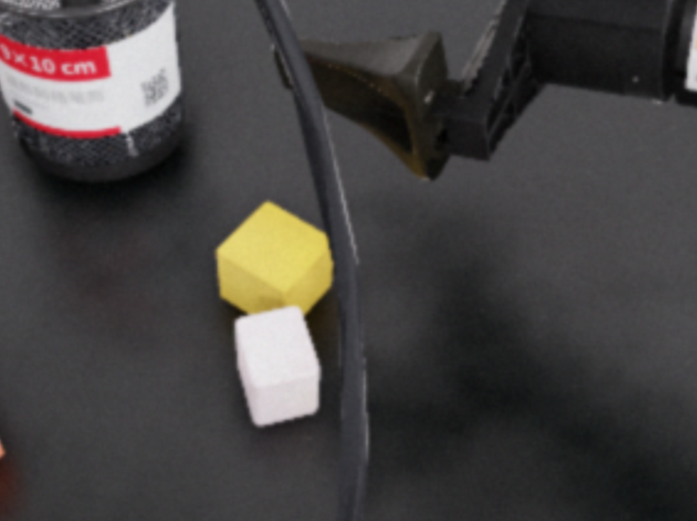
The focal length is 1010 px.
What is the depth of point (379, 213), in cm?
46.9
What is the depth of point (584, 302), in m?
0.45
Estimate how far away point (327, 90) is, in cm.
37.6
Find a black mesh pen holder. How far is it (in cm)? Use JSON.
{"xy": [147, 107], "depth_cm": 44.5}
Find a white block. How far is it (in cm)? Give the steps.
Pixel: (278, 361)
Edges: (264, 311), (291, 418)
Size in the image = √((291 − 264)² + (418 − 311)²) = 110 px
Real size ≈ 4.3 cm
Distance = focal length × real size / size in the image = 1010 × 4.3 / 110 = 39.5 cm
